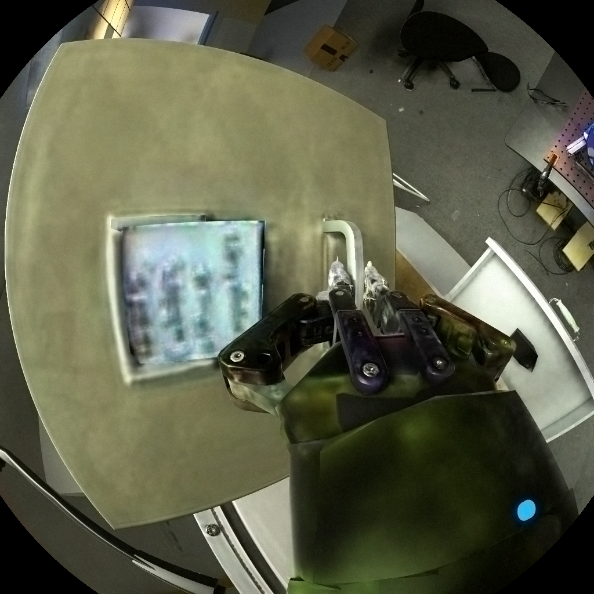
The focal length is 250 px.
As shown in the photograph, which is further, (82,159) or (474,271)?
(474,271)

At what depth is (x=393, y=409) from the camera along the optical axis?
65 mm

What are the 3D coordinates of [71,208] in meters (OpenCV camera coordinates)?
(-0.111, -0.044, 0.079)

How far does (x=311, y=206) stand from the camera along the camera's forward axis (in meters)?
0.164

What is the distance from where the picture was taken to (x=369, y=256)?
0.206m

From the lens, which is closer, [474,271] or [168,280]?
[168,280]

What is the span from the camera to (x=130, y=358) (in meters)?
0.106

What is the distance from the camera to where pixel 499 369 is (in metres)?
0.079

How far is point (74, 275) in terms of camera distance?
0.085 metres

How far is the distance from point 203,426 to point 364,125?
0.281m

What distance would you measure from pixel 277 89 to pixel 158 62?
8.7cm

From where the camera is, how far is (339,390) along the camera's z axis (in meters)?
0.073

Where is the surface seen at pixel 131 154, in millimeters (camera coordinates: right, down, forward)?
(-86, -74, 93)

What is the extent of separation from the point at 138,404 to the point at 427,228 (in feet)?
4.765

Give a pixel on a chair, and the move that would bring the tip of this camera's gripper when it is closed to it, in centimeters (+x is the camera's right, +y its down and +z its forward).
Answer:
(427, 50), offset (65.8, -130.8, 53.1)

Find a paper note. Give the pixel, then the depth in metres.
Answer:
(202, 283), 0.123 metres

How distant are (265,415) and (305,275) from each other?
0.104 m

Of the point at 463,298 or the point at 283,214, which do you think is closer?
the point at 283,214

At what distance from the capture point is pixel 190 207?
0.117 m
